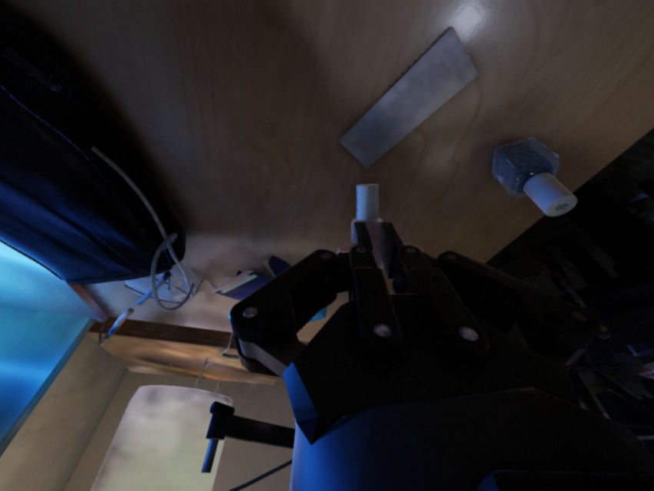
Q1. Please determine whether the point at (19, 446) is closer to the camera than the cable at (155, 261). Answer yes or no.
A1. No

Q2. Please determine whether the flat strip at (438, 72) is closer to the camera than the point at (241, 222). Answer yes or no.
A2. Yes

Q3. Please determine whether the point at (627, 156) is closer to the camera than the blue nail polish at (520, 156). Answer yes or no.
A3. No

